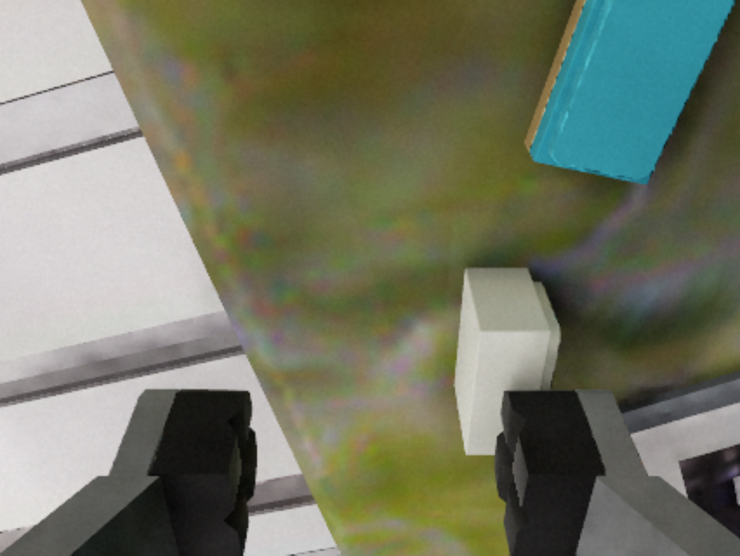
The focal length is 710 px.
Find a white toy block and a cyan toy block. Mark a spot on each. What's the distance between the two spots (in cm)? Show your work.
White toy block: pixel (518, 330), depth ≈ 9.4 cm
Cyan toy block: pixel (638, 106), depth ≈ 8.5 cm
Difference in the image plane ≈ 3.0 cm
Depth difference = 9.4 - 8.5 = 0.9 cm
Total distance = √(difference in the image plane² + depth difference²) = √(3.0² + 0.9²) = 3.1 cm
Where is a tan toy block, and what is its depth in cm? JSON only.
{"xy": [577, 14], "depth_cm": 8.5}
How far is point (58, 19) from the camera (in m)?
0.088
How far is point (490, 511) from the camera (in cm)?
14.0
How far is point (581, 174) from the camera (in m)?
0.099
